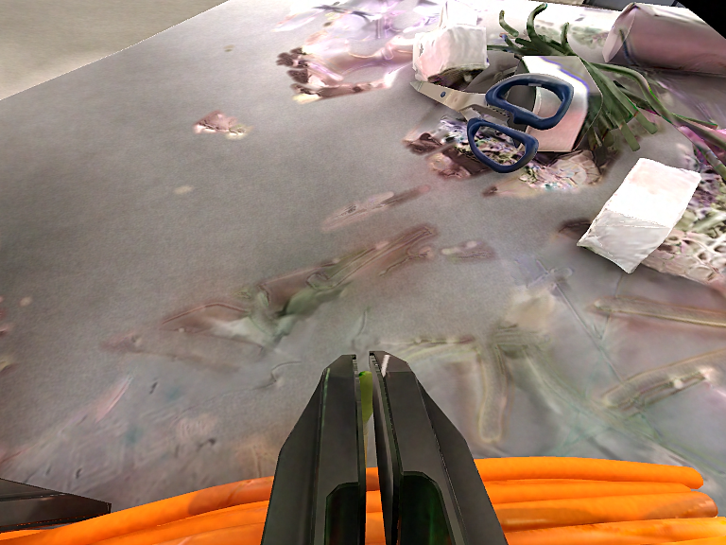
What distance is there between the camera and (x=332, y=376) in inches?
3.01

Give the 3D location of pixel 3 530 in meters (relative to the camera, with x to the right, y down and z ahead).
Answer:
(-0.114, 0.082, 0.103)

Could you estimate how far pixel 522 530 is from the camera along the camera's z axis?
0.109 metres

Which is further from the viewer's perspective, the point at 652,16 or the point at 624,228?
the point at 652,16

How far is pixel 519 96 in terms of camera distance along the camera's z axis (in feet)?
1.007

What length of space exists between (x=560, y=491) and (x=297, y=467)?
0.113m

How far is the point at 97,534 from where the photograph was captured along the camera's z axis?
4.35 inches

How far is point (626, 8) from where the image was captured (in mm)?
382

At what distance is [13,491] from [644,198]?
338 mm

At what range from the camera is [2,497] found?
0.356ft

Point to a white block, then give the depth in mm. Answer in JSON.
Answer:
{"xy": [466, 49], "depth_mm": 322}

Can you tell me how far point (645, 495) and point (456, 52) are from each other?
36.2cm

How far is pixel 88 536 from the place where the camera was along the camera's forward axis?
0.110 meters

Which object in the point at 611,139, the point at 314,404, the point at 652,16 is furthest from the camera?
the point at 652,16

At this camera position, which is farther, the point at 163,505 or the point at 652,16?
the point at 652,16

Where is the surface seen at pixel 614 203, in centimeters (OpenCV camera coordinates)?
(16.4, -4.4, 21.0)

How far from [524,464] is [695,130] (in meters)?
0.334

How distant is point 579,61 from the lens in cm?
29.3

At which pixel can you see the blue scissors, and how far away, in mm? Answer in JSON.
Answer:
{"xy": [454, 101], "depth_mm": 324}
